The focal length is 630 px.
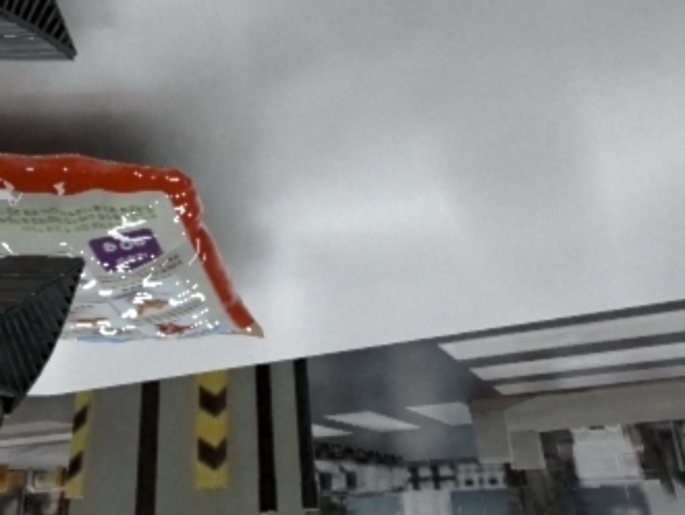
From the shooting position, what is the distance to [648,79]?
24.1cm

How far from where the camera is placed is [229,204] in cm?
30.8

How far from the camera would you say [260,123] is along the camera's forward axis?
0.243m

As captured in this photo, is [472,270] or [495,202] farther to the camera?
[472,270]

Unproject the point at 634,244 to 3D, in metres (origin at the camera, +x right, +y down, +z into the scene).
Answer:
(0.177, -0.009, 0.406)

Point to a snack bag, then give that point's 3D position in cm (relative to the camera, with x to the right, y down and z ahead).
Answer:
[169,264], at (-7.4, 0.3, 26.4)

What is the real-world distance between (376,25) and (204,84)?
0.064 metres

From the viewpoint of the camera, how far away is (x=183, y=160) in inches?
10.42

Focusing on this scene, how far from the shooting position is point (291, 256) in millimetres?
381

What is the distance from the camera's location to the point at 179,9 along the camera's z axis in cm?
18.1

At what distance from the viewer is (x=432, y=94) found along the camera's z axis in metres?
0.236

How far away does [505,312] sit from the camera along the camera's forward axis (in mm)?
537

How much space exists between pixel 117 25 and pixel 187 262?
0.112 metres

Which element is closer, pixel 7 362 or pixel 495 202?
pixel 7 362

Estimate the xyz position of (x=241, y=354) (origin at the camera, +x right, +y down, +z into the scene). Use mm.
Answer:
(-98, 93, 615)

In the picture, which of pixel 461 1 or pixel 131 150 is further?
pixel 131 150

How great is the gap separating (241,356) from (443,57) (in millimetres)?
460

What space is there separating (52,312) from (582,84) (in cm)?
19.9
